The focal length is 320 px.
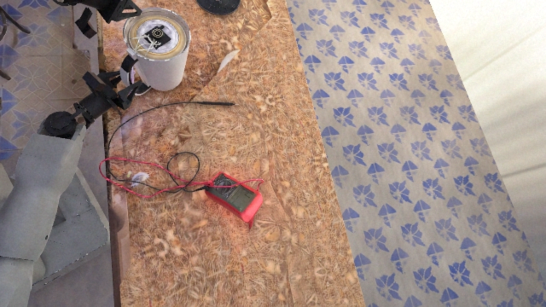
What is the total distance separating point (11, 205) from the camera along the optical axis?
679 mm

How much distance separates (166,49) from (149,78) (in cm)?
12.5

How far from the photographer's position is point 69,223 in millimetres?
1490

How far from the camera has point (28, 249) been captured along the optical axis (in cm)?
67.0

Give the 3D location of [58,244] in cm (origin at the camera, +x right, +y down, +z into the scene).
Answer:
(-96.4, 40.8, 145.2)

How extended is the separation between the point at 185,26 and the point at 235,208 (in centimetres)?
50.2

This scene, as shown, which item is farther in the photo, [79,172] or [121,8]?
[79,172]

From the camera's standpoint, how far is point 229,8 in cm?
115.6

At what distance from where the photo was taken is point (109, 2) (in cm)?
73.2

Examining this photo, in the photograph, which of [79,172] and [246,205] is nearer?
[246,205]

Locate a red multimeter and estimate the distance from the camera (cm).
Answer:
[248,205], 84.2 cm

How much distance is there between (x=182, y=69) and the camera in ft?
3.05

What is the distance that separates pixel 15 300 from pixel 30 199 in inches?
7.81

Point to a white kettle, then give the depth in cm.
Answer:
[168,45], 83.0 cm

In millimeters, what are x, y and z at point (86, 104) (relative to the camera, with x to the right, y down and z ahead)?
(-469, -123, 812)

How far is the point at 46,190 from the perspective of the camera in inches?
28.23

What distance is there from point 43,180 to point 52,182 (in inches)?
0.64

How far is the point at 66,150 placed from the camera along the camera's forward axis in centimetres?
75.4

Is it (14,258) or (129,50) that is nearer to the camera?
(14,258)
